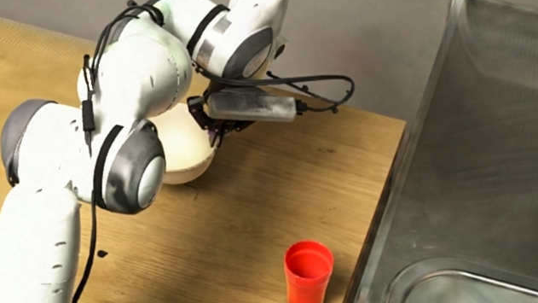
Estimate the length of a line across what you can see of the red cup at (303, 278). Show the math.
Actual span ≈ 6.4 cm
Opposite edges: (286, 278), (328, 278)
Span in the image = 328 - 286 = 42 px
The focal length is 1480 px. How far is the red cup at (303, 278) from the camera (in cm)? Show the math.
Distance from the camera = focal length * actual span / span in the image = 1480 * 6.4 / 42 = 225.5 cm
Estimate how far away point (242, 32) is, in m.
2.13
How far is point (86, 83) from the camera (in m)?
1.83
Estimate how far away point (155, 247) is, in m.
2.37
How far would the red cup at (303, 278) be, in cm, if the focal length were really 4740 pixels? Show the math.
Distance from the camera = focal length * actual span / span in the image = 4740 * 6.4 / 42 = 722.3 cm
